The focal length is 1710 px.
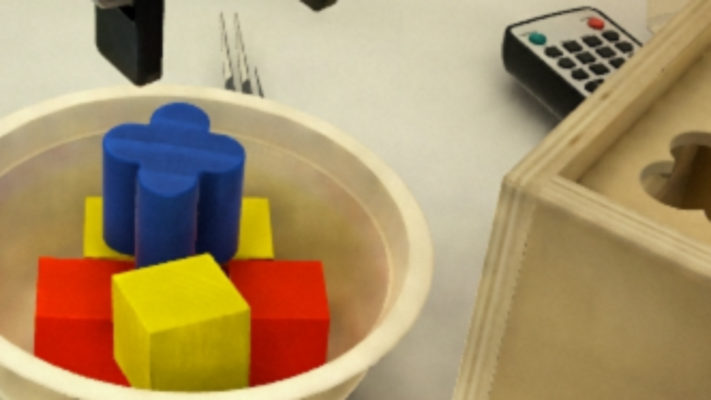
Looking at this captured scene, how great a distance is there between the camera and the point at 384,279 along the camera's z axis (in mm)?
535

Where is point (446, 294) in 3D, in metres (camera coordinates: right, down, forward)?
(0.032, 0.033, 0.597)

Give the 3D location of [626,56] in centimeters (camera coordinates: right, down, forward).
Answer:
(10.9, -5.8, 69.1)

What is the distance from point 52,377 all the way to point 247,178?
0.142m

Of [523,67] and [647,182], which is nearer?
[647,182]

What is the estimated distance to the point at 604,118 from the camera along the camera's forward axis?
1.434ft

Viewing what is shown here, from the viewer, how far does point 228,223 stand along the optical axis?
1.711 feet

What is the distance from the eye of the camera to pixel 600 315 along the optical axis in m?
0.416

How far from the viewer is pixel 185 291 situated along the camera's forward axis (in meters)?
0.473

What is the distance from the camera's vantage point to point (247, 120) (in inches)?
22.31

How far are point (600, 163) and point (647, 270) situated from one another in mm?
47

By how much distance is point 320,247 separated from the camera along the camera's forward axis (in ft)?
1.862

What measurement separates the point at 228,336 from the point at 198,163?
0.206 feet

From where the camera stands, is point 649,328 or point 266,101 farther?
point 266,101

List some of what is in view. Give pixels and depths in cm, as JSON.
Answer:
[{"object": "blue block", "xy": [159, 167], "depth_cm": 50.4}]

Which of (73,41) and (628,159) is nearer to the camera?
(628,159)

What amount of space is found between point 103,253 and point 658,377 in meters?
0.193

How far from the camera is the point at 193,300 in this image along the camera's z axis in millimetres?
470
